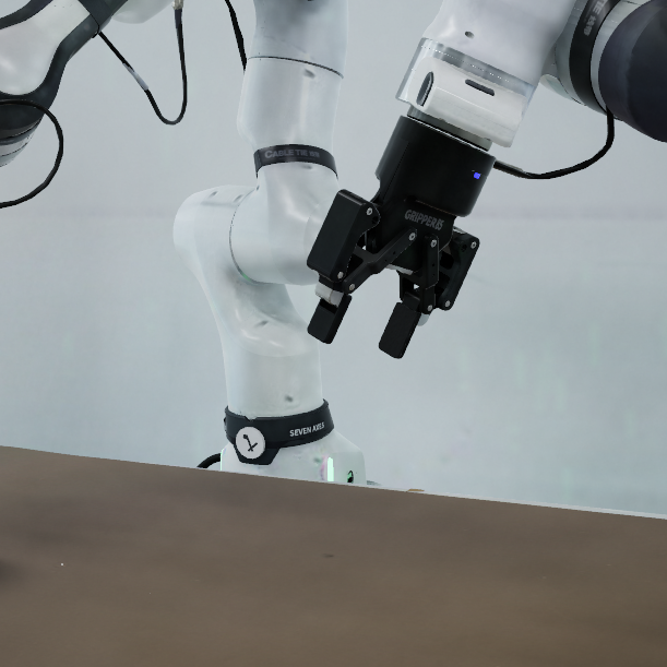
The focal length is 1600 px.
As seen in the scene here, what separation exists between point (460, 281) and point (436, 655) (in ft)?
0.915

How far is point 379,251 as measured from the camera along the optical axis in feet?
3.622

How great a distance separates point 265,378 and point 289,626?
541 millimetres

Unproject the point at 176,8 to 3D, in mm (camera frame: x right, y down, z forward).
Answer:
(-174, -361, 1771)

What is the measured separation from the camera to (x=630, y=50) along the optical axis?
1.050m

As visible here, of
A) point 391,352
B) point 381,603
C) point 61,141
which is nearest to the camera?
point 391,352

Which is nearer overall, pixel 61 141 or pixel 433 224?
pixel 433 224

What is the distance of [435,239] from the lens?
1.132 metres

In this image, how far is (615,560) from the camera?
1372 millimetres

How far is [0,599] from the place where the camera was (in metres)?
1.363

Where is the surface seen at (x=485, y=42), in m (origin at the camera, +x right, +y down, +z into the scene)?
(0.102, -0.195, 1.070)

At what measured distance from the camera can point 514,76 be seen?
107.8 cm

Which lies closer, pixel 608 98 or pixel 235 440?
pixel 608 98

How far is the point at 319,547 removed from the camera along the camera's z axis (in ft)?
4.765

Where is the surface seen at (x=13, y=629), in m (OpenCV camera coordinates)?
(-0.259, 0.239, 1.292)

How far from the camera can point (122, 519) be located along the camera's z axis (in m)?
1.573

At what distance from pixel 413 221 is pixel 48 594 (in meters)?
0.495

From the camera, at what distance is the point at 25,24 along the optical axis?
146.0 centimetres

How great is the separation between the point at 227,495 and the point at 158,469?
13.8 cm

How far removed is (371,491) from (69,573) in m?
0.341

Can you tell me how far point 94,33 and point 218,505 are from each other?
47.8 cm

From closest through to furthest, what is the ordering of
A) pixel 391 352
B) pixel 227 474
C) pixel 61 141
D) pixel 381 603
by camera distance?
1. pixel 391 352
2. pixel 381 603
3. pixel 61 141
4. pixel 227 474

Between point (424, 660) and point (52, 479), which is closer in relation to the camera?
point (424, 660)
